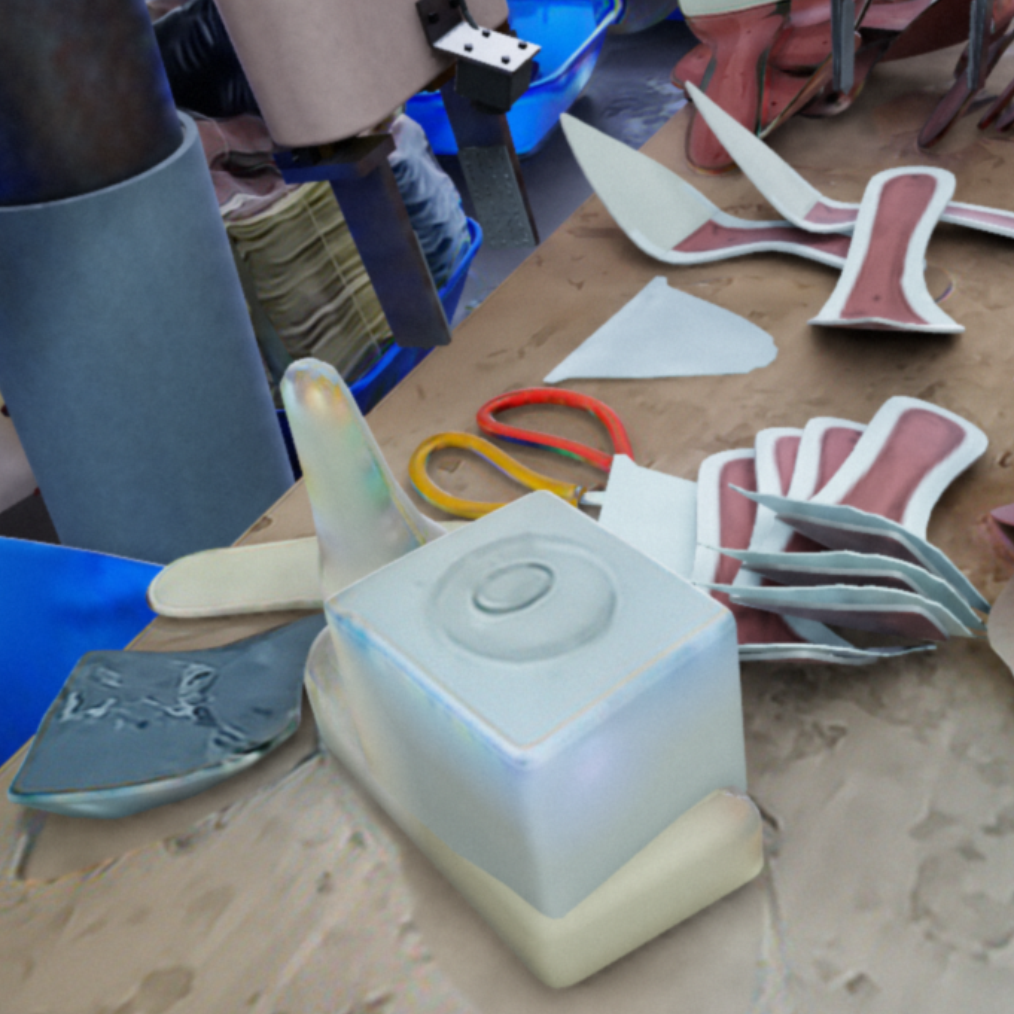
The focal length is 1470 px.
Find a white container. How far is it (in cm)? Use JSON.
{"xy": [524, 618], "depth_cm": 49.1}
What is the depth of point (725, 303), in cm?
90.0
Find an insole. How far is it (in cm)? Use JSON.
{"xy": [886, 486], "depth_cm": 68.4}
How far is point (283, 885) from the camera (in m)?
0.559
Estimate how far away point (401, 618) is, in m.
0.496
